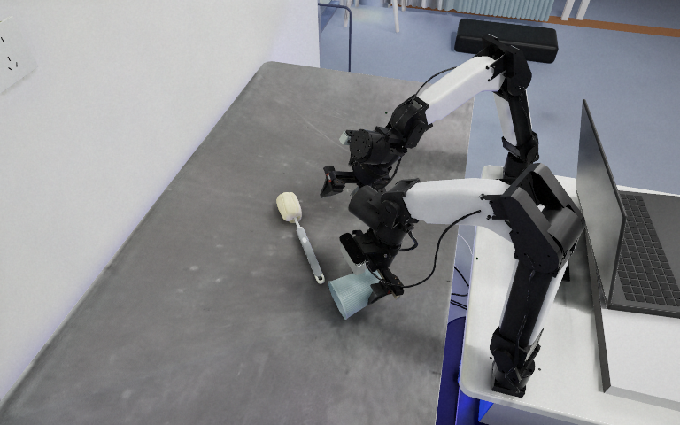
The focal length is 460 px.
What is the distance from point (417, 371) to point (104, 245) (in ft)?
2.41

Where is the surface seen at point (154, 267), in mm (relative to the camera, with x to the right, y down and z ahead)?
(-422, 126, 1057)

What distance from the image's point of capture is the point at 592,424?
0.83m

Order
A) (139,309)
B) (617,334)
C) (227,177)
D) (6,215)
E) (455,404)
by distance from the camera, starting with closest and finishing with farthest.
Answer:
(6,215) < (617,334) < (139,309) < (227,177) < (455,404)

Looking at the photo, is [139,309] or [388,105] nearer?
[139,309]

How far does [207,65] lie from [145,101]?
0.30 m

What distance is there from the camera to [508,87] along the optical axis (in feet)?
3.11

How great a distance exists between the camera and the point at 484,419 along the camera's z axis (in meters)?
1.37

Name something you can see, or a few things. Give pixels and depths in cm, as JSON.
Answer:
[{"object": "cup brush", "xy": [291, 212], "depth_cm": 112.2}, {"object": "laptop computer", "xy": [649, 249], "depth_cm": 102.1}]

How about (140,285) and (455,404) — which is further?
(455,404)

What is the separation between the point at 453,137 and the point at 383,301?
632 mm

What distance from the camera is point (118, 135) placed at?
3.361 ft

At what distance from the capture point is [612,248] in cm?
85.0

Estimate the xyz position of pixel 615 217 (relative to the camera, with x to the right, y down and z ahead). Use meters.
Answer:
(0.479, 0.008, 0.807)

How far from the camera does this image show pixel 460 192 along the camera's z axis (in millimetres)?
657

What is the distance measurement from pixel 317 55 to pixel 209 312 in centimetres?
172.1

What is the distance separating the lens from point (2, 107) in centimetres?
74.5

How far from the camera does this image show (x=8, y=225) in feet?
2.62
